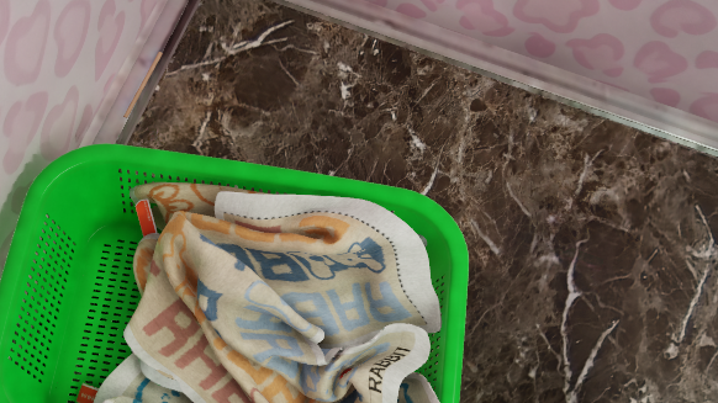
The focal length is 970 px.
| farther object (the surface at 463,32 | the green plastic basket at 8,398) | surface at 463,32 |
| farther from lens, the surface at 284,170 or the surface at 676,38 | surface at 676,38 |
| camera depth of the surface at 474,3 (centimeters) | 106 |
